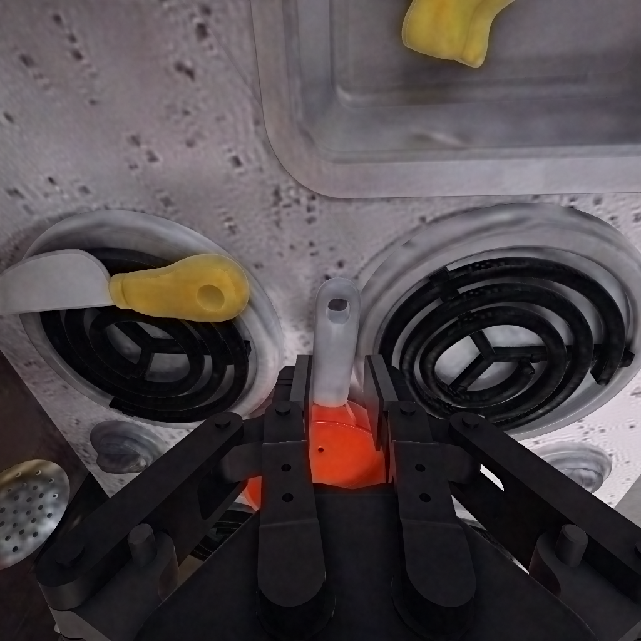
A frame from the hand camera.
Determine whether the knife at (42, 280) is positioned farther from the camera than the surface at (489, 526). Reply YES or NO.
YES
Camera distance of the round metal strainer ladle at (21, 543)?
6.8in
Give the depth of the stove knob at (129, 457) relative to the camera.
9.9in
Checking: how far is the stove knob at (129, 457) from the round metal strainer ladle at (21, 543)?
3.1in
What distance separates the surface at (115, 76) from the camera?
5.2in
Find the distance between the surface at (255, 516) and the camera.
3.5in
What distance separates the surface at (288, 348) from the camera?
7.8in
